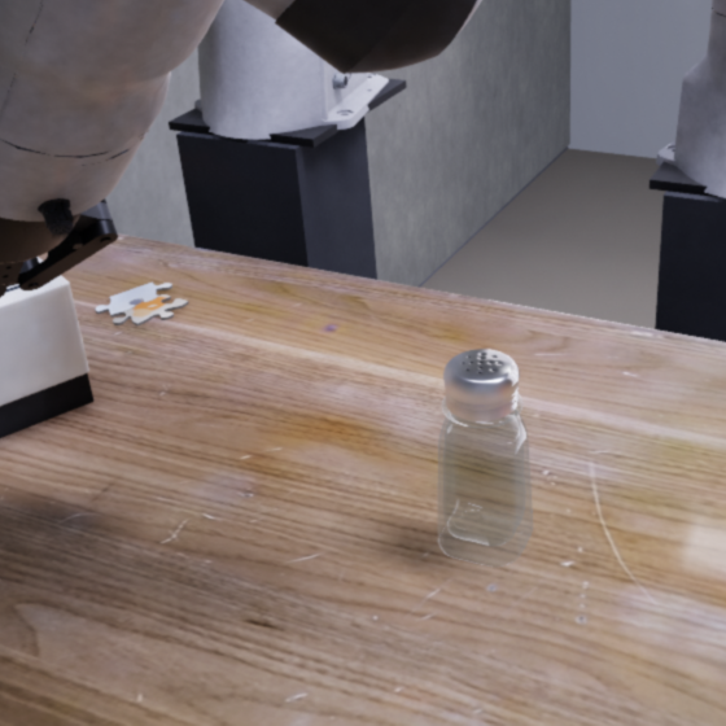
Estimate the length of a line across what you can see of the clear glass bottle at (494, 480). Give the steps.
Real span ~ 4.4 cm
Opposite edges: (438, 480), (530, 480)
Span in pixels = 530 - 438 = 92 px
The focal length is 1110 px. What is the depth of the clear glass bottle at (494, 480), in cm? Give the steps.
Distance from the camera = focal length * real span / span in pixels = 1110 * 4.4 / 92 = 53.1 cm
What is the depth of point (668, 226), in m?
0.94
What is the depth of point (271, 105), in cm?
107.3
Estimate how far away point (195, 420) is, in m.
0.65
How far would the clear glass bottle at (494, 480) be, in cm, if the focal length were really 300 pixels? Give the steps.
Distance from the camera = focal length * real span / span in pixels = 300 * 4.4 / 92 = 14.3 cm
